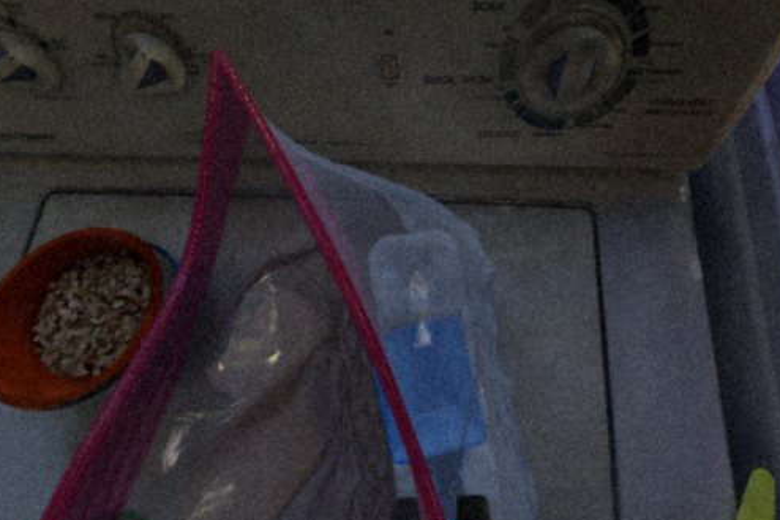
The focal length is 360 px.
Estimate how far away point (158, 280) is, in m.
0.232
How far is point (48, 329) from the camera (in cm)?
24.5
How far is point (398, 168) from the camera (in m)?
0.326
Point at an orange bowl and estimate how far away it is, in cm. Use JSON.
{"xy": [7, 318], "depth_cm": 23.9}
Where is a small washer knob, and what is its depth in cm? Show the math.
Position in the image: (152, 60)
Opposite edges: (153, 36), (153, 93)
Apparent size = 93 - 36 = 57 px
Actual size ≈ 3.7 cm
Distance = focal length · actual size / apparent size = 360 · 3.7 / 57 = 23.4 cm
